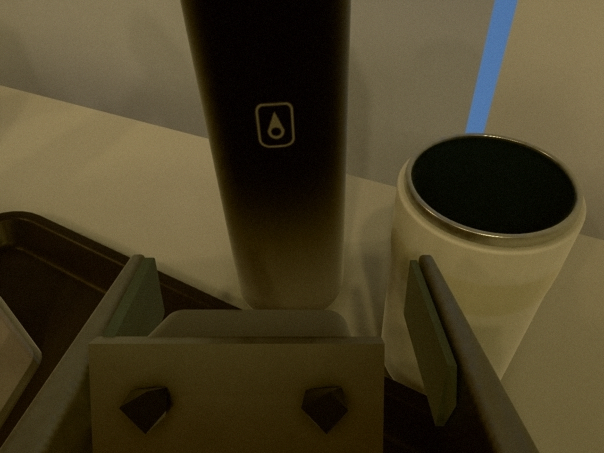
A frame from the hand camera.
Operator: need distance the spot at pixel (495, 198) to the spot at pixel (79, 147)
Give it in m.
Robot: Roughly 0.404 m in a straight line.
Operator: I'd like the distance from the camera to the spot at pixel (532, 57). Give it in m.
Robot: The depth is 0.393 m.
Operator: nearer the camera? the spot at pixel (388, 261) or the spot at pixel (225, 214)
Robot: The closer one is the spot at pixel (225, 214).
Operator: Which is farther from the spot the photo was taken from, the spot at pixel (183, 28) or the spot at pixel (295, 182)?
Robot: Looks like the spot at pixel (183, 28).
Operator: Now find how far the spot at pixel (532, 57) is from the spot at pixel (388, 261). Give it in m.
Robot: That's roughly 0.212 m.
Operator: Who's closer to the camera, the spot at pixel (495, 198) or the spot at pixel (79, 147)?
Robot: The spot at pixel (495, 198) is nearer.
